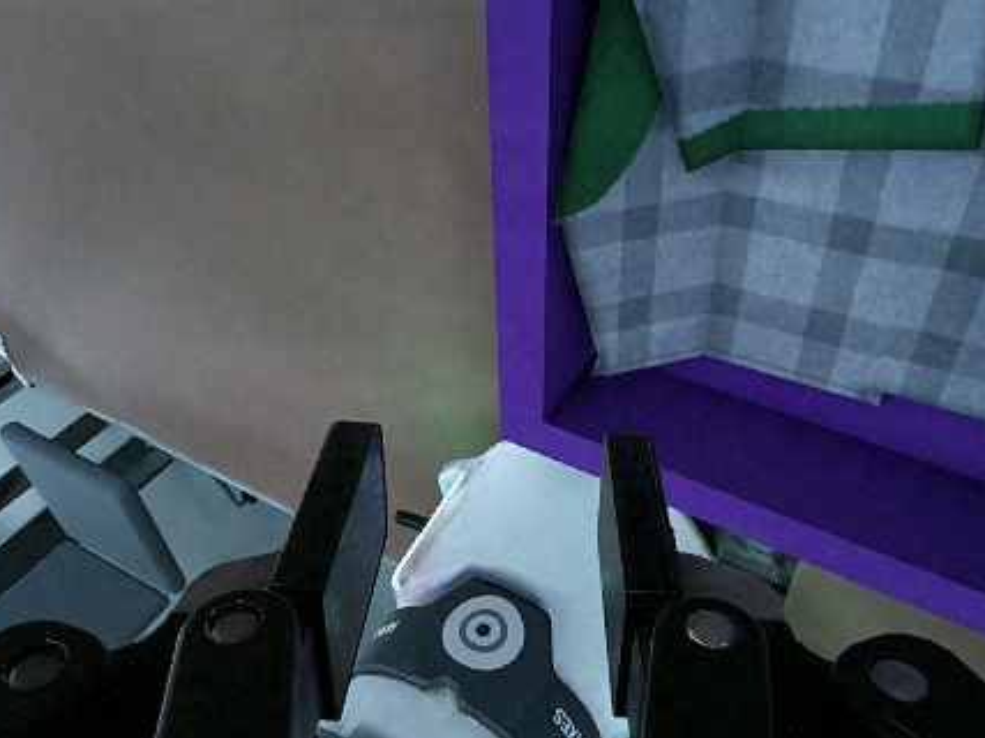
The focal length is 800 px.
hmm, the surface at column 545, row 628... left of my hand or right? Right
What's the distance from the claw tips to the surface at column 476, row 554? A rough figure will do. Around 25 cm
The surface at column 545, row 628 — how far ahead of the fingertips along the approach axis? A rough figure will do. Around 14 cm
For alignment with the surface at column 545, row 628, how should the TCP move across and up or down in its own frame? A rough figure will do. Right: 1 cm / down: 18 cm
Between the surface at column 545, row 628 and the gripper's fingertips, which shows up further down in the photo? The surface at column 545, row 628
